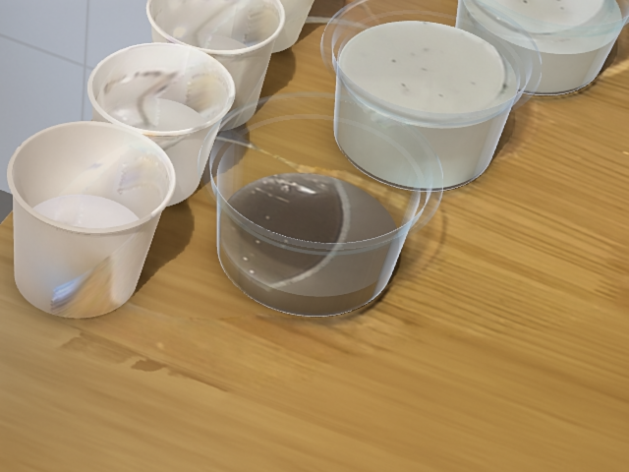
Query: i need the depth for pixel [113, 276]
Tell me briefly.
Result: 676 millimeters, roughly.
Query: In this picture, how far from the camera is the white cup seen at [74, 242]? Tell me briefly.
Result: Maybe 657 millimeters.
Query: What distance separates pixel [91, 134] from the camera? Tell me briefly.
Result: Approximately 700 millimeters.
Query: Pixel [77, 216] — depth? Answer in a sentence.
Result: It's roughly 705 millimeters from the lens.
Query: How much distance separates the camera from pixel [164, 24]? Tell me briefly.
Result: 792 millimeters, roughly.
